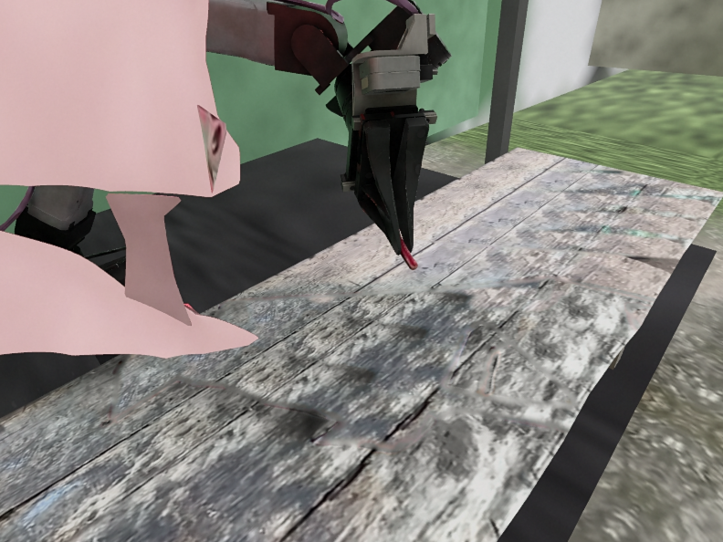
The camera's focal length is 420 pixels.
Does the spot at pixel 166,122 or the spot at pixel 222,32 sit farther from the camera?
the spot at pixel 222,32
Does the spot at pixel 325,41 or the spot at pixel 143,144 sit farther from the camera?
the spot at pixel 325,41
Does the spot at pixel 188,1 or the spot at pixel 216,7 sit farther from the camera?
the spot at pixel 216,7
Where along the depth axis is the spot at pixel 160,190, counting from the camera, in inches?
11.4 in
